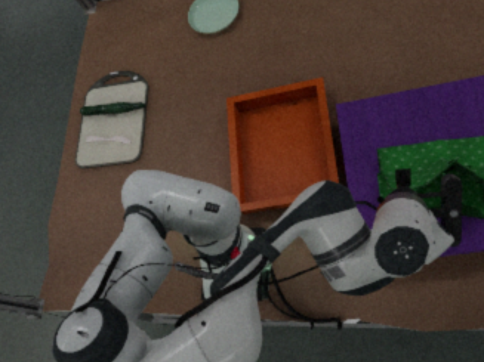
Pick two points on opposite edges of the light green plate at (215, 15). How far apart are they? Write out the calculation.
Actual size ~ 18.1 cm
Edges: (187, 12), (237, 12)
Size in the image = 237 - 187 = 50 px
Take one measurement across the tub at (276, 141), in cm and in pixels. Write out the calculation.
Actual size ~ 29.3 cm
Edges: (229, 154), (331, 138)
Size in the image = sqrt((331 - 229)**2 + (154 - 138)**2) = 103 px
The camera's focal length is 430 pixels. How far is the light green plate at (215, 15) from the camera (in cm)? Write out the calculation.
Distance = focal length * actual size / size in the image = 430 * 18.1 / 50 = 155.7 cm
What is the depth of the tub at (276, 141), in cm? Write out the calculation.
Distance = focal length * actual size / size in the image = 430 * 29.3 / 103 = 122.3 cm
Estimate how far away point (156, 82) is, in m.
1.457
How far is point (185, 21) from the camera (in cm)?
151.5
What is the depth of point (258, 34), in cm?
142.3
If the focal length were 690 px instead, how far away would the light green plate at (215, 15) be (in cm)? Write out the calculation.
Distance = focal length * actual size / size in the image = 690 * 18.1 / 50 = 249.8 cm
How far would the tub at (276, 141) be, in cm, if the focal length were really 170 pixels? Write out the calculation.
Distance = focal length * actual size / size in the image = 170 * 29.3 / 103 = 48.4 cm
